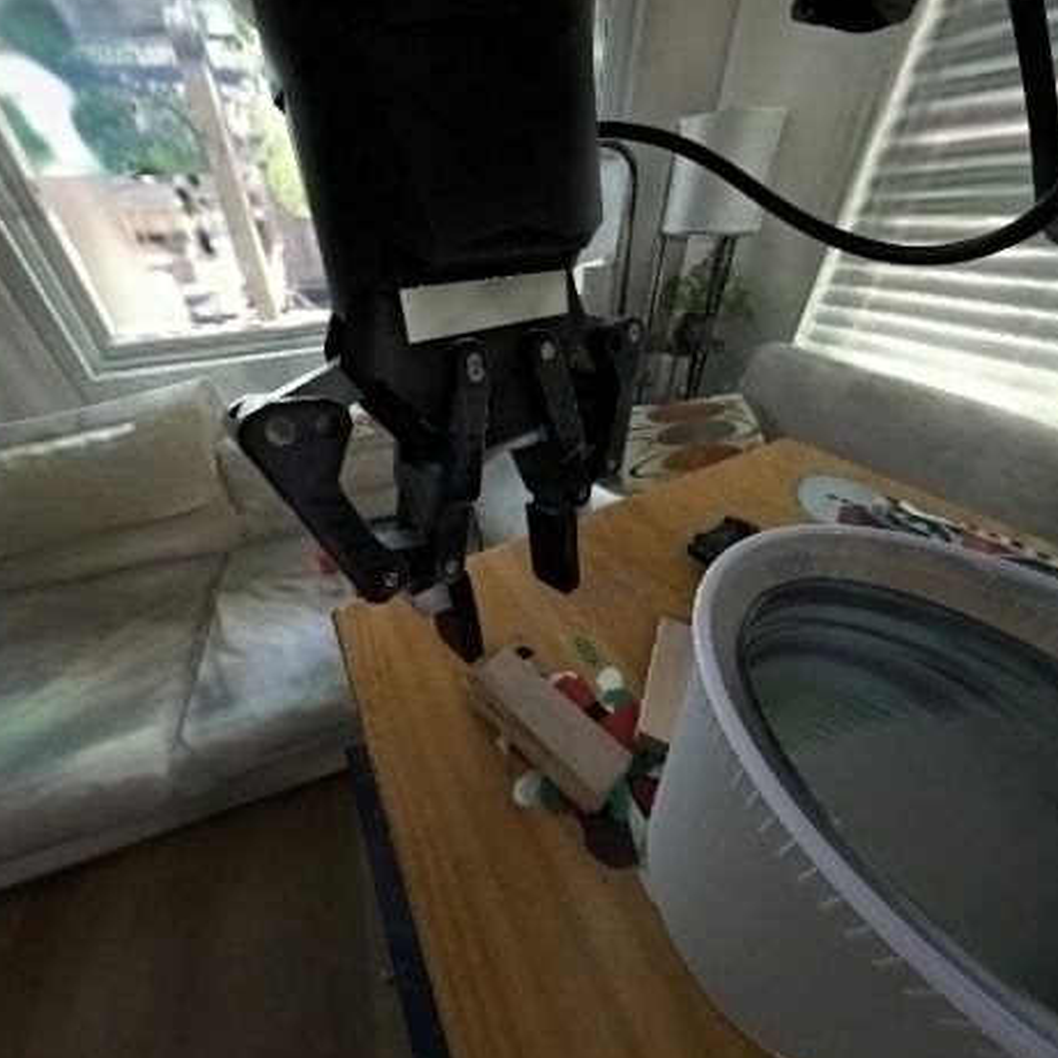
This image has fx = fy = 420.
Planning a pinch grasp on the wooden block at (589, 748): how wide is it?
28 mm
